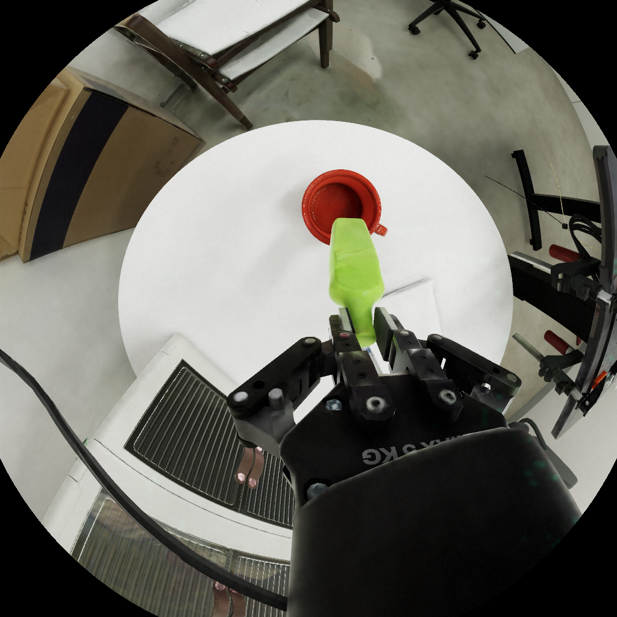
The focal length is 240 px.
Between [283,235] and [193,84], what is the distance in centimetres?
119.3

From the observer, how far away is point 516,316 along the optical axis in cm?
119.8

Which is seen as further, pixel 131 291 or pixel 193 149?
pixel 193 149

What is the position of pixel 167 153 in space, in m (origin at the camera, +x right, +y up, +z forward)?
(-0.591, 0.646, 0.716)

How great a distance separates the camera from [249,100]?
77.7 cm

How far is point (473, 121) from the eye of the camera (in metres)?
0.75

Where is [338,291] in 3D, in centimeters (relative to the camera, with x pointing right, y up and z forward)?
(2.2, 1.2, 16.8)

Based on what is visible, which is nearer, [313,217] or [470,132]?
[313,217]

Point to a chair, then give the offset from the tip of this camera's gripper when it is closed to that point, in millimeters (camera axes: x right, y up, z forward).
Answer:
[201, 79], offset (-329, 636, 214)

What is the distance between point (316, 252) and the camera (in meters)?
0.35

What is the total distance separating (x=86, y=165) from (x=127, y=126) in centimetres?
16.8

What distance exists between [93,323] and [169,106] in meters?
1.12

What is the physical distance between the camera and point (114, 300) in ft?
2.12

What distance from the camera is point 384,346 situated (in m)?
0.14

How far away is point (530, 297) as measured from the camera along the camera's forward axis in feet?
1.28

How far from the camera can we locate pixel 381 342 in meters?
0.14

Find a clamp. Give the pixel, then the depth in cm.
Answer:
(554,363), 27.8 cm

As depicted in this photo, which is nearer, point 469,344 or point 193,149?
point 469,344

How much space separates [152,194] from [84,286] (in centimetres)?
57.8

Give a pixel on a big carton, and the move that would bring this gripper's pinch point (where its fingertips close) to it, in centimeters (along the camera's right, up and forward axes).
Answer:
[102, 137], offset (-60.7, 48.3, 18.3)
